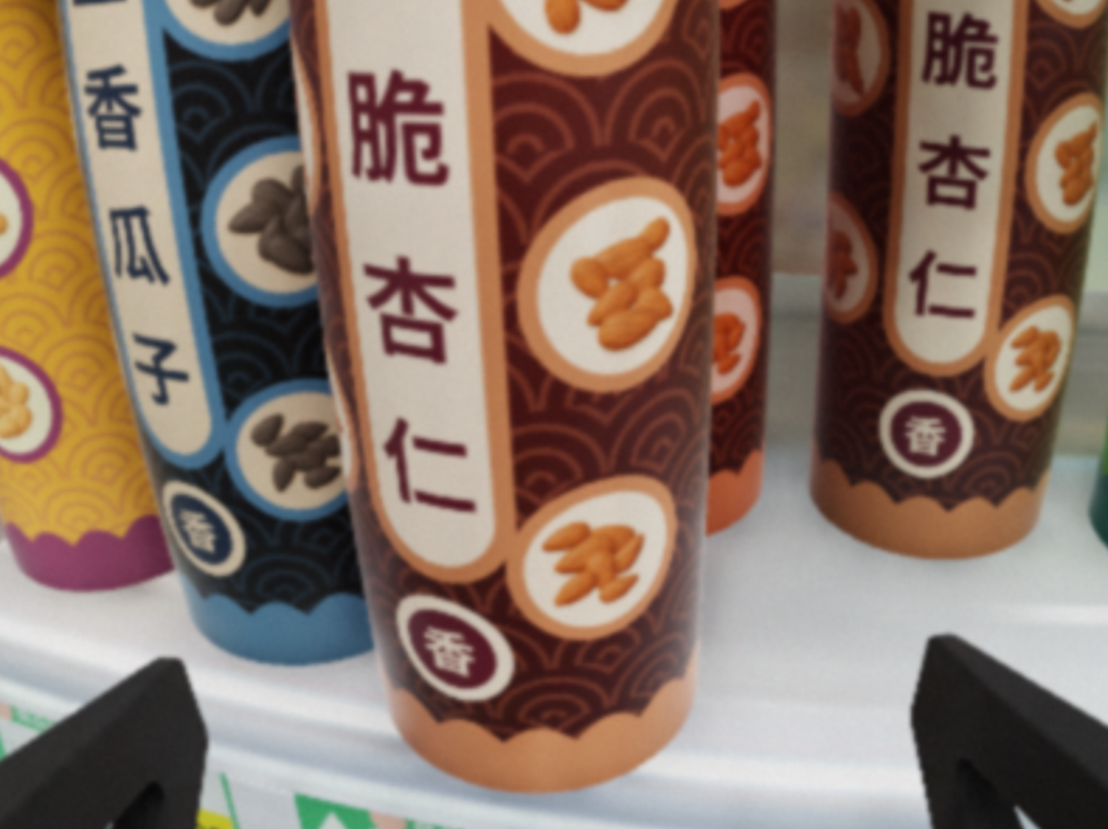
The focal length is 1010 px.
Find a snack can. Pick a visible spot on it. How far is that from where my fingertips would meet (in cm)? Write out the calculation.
Where the fingertips would meet: at (556, 702), depth: about 10.7 cm
Snack can: at (504, 170), depth: about 13.0 cm
Forward = object depth - fingertip depth = 13.0 - 10.7 = 2.3 cm
Right of the fingertips: about -0.7 cm
Down from the fingertips: about -6.2 cm
Distance = sqrt(forward^2 + right^2 + down^2) = sqrt(2.3^2 + (-0.7)^2 + (-6.2)^2) = 6.6 cm
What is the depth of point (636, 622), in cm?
16.7
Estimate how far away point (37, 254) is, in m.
0.200
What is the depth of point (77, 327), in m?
0.209
